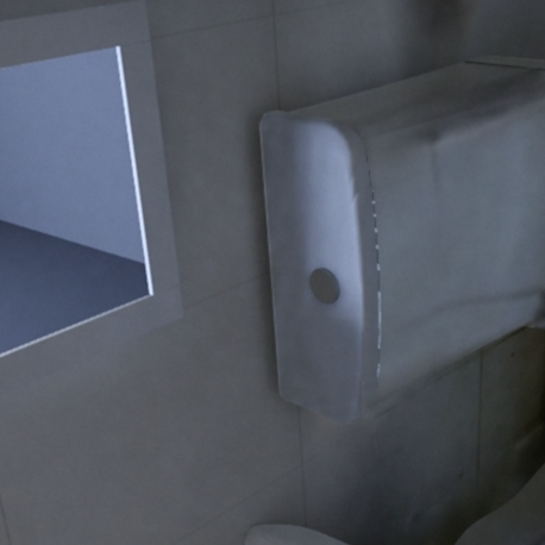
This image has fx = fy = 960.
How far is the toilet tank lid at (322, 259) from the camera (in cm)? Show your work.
Physical span ≈ 36.2 cm
Opposite edges: (312, 115), (335, 420)
Span in the image = √((335 - 312)² + (420 - 115)²) = 306 px
Distance = focal length × physical span / span in the image = 960 × 36.2 / 306 = 113.6 cm
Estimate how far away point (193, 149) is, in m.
1.063
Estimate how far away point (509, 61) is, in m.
1.275
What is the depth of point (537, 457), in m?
1.899
